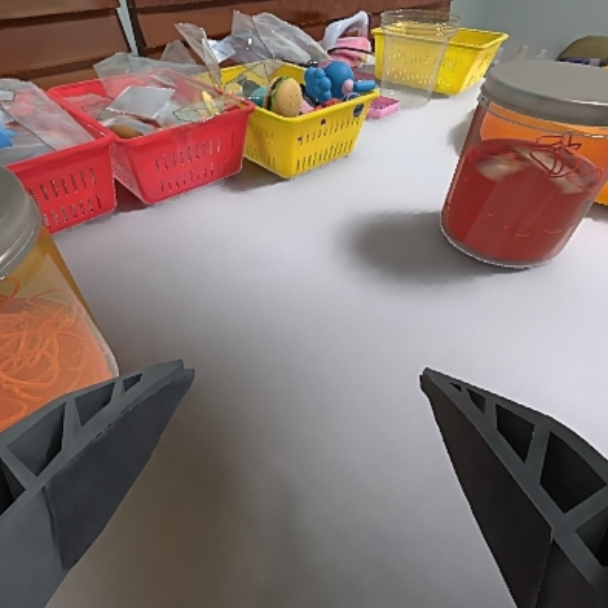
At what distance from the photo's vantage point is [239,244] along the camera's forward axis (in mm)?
263

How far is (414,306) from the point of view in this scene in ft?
0.744

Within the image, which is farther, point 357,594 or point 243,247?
point 243,247

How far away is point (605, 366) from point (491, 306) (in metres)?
0.061

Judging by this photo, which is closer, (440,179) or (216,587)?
(216,587)

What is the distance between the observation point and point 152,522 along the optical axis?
0.457 ft

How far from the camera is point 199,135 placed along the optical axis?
28.0cm

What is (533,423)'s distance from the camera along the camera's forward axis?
90 millimetres

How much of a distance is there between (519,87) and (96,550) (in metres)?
0.278

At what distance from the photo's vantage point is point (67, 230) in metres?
0.267

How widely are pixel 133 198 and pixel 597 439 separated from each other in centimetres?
33.4

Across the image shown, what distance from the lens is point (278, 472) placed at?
15.5 centimetres

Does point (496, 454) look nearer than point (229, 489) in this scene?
Yes

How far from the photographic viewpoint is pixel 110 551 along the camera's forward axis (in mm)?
132

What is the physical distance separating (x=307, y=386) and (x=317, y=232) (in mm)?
132

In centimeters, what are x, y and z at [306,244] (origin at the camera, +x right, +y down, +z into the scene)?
(0.0, -4.3, 26.6)

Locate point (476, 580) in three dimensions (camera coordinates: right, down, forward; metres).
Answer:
(0.058, 0.095, 0.133)
